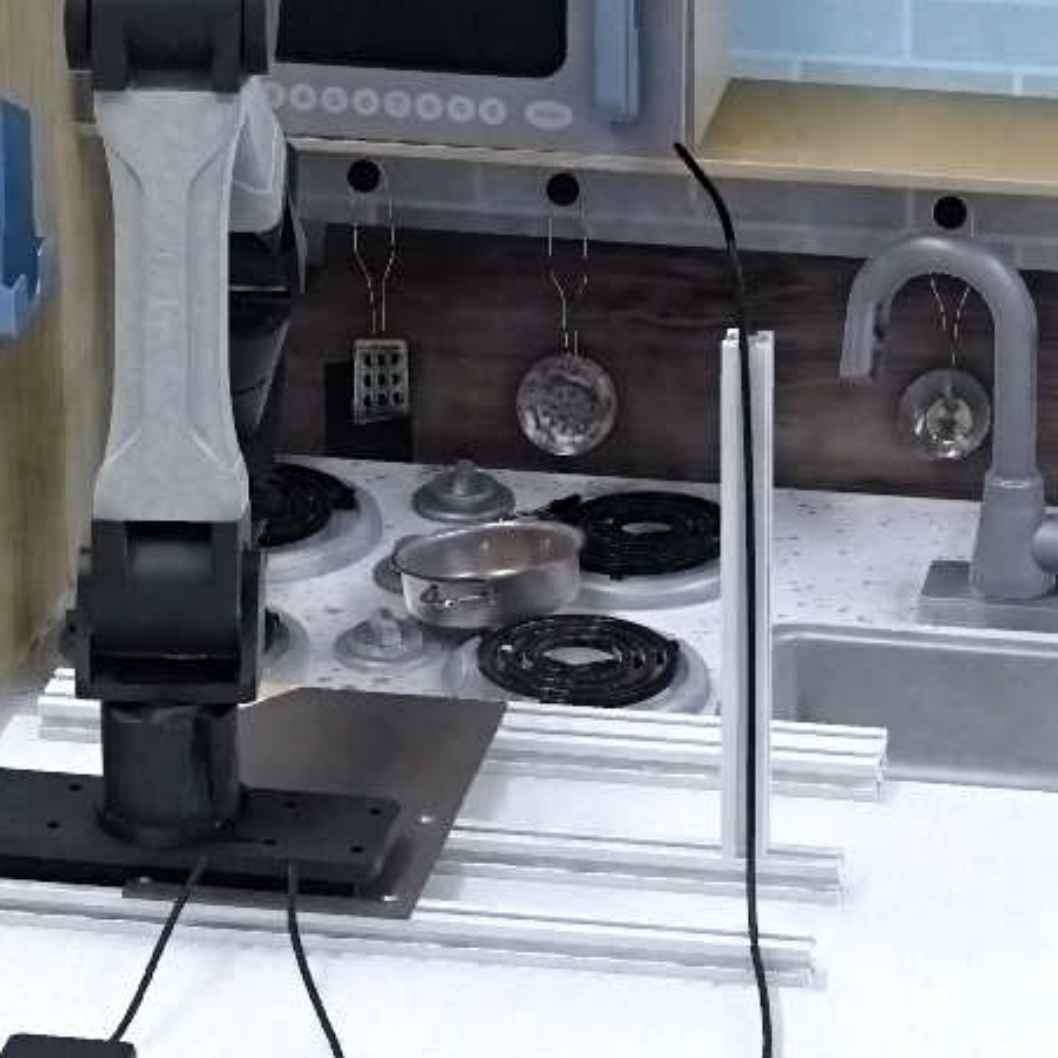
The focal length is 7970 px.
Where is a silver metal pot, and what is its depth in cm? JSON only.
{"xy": [507, 573], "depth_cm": 396.6}
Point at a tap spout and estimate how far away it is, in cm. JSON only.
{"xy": [880, 270], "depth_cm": 398.0}
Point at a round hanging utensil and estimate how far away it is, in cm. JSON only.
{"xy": [582, 371], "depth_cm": 416.6}
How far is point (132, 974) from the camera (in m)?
3.543
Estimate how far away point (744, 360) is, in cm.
350.9
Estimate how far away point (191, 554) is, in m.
3.552
